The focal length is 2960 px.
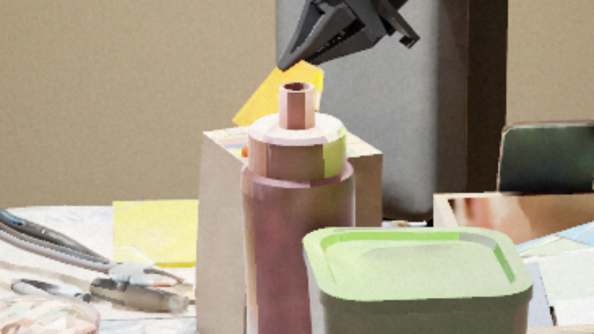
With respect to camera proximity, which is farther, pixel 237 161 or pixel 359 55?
pixel 359 55

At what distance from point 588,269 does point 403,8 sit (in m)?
0.502

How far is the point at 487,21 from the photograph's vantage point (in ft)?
9.272

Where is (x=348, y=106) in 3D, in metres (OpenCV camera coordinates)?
(0.047, -0.056, 2.716)

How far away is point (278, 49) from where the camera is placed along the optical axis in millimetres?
2742

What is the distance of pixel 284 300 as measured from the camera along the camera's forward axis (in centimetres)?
206.1

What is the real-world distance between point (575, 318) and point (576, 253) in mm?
127

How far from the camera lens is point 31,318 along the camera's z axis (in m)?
1.958

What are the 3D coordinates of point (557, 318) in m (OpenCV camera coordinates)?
(0.188, 0.109, 2.135)

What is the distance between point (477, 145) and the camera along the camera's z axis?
2.851 meters

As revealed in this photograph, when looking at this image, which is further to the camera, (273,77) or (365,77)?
(365,77)

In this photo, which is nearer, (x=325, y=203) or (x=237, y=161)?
(x=325, y=203)

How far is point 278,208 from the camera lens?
6.683 ft

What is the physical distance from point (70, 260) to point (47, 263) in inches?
3.94

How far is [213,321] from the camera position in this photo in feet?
7.442

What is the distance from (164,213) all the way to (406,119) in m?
0.266

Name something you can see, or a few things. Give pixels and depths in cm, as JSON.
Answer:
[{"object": "black smartphone", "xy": [559, 153], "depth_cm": 233.5}, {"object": "dark grey pliers", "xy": [67, 250], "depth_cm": 235.6}]

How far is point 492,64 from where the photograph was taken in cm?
285.0
